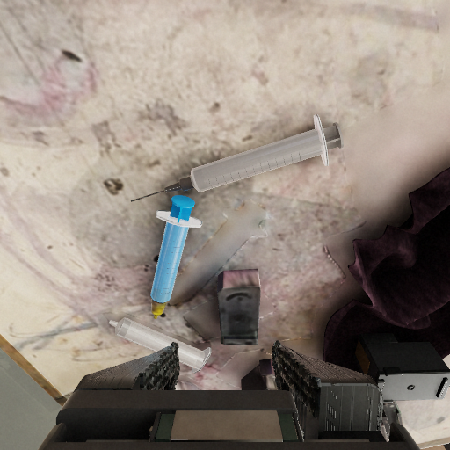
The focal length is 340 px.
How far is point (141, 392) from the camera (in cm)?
10.5
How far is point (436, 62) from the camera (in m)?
0.182
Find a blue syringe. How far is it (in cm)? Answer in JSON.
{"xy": [161, 287], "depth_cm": 23.9}
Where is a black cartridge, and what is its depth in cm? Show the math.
Location: (236, 330)
Edges: (239, 270), (239, 345)
Span in the image = 345 - 270 = 75 px
Physical span ≈ 5.8 cm
Depth = focal length * physical span / span in the image = 340 * 5.8 / 75 = 26.3 cm
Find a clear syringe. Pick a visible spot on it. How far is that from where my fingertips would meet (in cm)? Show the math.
Where the fingertips would meet: pixel (226, 355), depth ≈ 18.6 cm
Clear syringe: pixel (312, 145), depth ≈ 18.9 cm
Ahead = object depth - fingertip depth = 18.9 - 18.6 = 0.3 cm
Right of the fingertips ≈ 4.8 cm
Down from the fingertips ≈ -11.6 cm
Straight-line distance = sqrt(ahead^2 + right^2 + down^2) = sqrt(0.3^2 + 4.8^2 + (-11.6)^2) = 12.6 cm
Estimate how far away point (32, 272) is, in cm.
25.2
